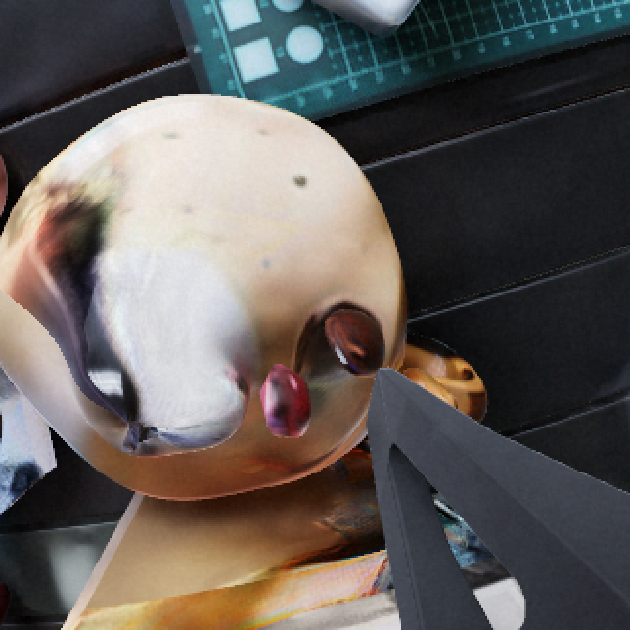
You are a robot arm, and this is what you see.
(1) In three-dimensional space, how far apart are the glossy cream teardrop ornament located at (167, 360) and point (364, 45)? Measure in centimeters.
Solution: 15.3 cm
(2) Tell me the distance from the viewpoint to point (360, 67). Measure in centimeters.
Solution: 21.2 cm
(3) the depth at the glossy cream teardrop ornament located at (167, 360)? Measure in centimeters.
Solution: 10.2 cm
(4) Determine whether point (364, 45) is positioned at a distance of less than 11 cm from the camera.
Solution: no
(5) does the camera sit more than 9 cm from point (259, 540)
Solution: yes
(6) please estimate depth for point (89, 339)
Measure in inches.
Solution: 4.0 in
